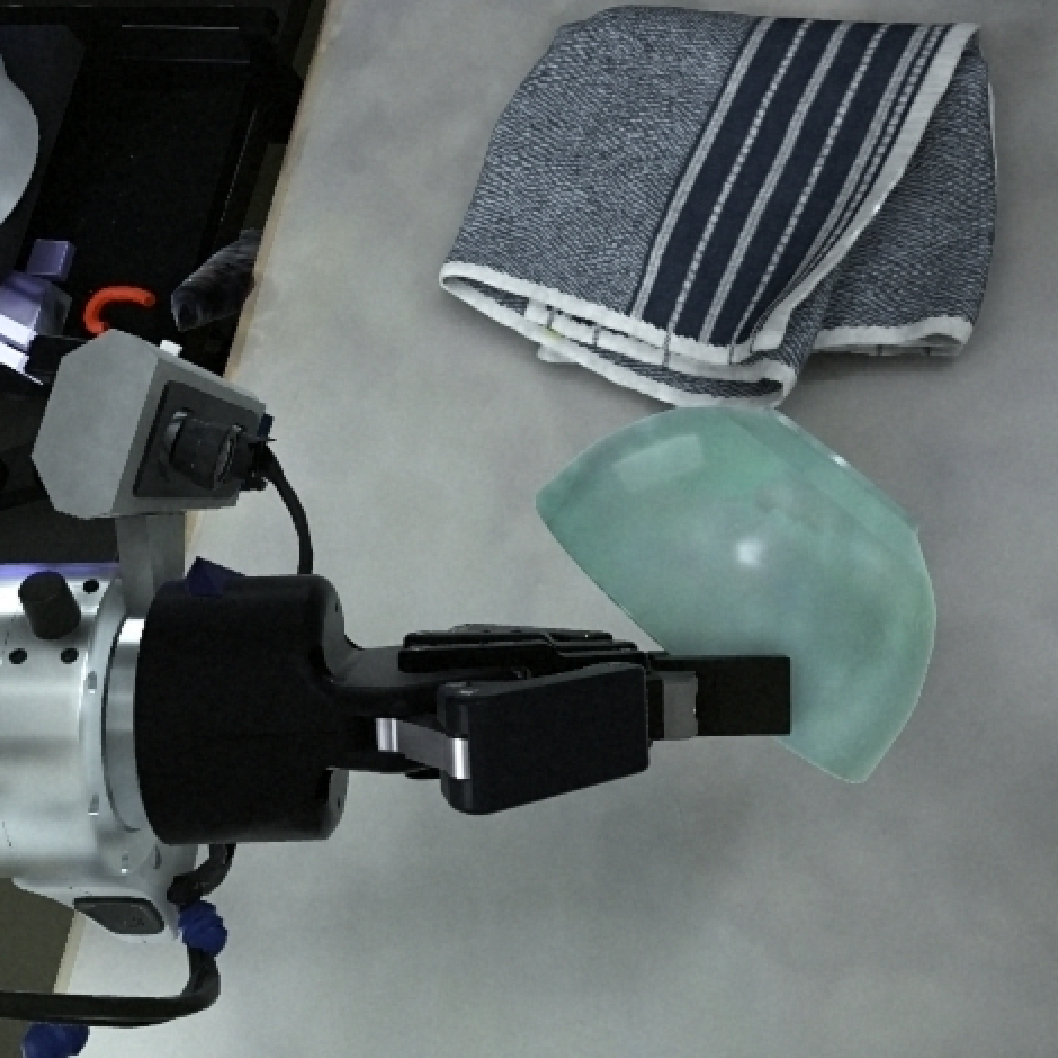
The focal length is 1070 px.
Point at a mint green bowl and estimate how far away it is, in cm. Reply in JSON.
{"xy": [782, 541], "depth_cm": 30.5}
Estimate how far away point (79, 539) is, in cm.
68.5
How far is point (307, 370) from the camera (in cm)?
65.4
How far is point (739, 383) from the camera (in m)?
0.556
